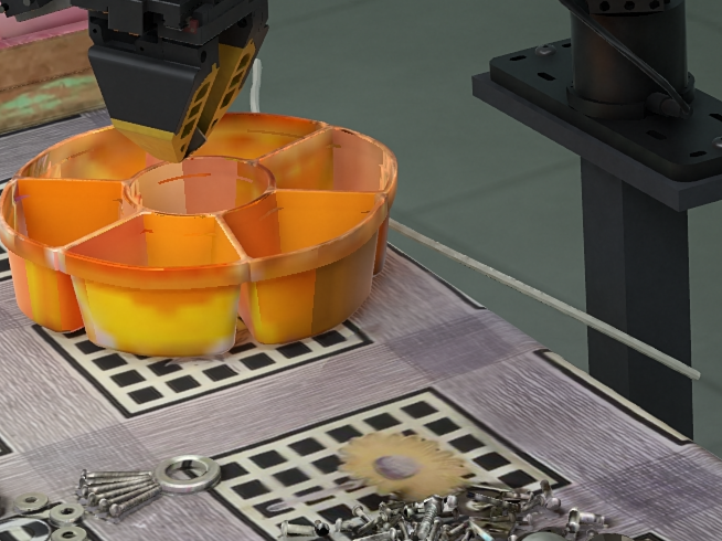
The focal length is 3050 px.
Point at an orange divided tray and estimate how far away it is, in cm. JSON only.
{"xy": [210, 260], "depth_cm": 150.8}
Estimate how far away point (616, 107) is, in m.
1.646
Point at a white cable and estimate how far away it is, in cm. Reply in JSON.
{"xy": [559, 306], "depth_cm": 161.2}
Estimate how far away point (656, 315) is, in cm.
170.6
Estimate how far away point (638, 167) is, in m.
1.612
